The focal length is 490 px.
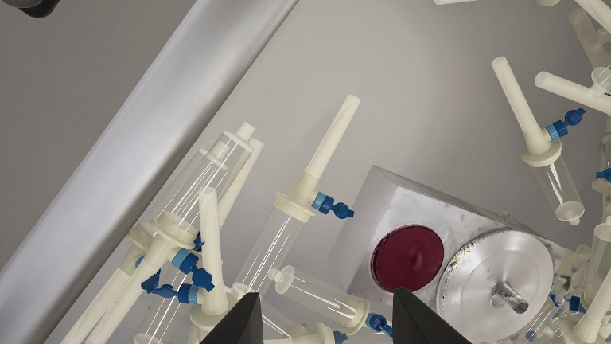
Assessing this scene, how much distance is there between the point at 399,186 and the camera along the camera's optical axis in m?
0.190

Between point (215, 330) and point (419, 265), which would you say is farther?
point (419, 265)

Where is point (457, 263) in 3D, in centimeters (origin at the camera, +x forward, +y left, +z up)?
(20.3, -6.3, -3.8)

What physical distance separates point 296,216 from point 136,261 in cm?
6.2

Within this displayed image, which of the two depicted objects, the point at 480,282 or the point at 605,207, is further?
the point at 605,207

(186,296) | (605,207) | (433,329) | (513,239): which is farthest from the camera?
(605,207)

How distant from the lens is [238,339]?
0.085 m

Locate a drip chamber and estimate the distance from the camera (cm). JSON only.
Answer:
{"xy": [537, 156], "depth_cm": 22.4}

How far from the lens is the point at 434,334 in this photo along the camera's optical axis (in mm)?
84

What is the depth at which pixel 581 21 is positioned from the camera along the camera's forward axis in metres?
0.202

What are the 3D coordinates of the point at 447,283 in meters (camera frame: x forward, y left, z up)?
(0.205, -0.059, -0.046)

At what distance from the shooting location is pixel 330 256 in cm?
22.2

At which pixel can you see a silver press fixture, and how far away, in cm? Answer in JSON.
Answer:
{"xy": [483, 277], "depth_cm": 20.8}

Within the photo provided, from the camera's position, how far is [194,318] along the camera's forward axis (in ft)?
0.591

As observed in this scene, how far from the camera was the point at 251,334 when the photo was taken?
9.6 cm

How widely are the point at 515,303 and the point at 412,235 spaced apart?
5.2 cm

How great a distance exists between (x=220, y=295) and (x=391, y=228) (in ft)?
0.231

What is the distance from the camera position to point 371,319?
0.221 m

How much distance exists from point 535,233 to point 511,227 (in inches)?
0.94
